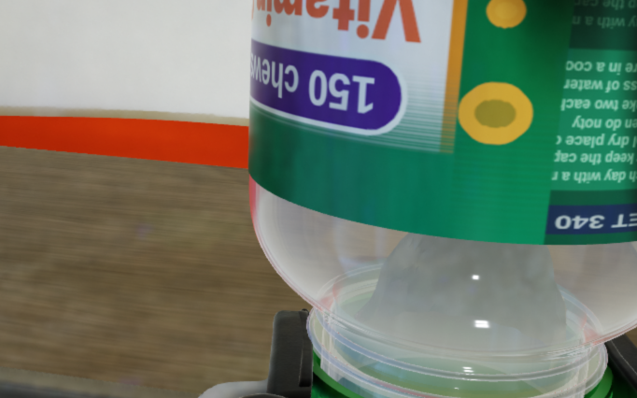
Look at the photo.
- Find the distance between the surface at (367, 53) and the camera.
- 10.7 centimetres
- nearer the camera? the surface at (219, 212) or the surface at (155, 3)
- the surface at (219, 212)
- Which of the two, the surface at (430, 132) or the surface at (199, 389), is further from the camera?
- the surface at (199, 389)
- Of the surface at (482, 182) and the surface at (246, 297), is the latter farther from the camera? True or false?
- true
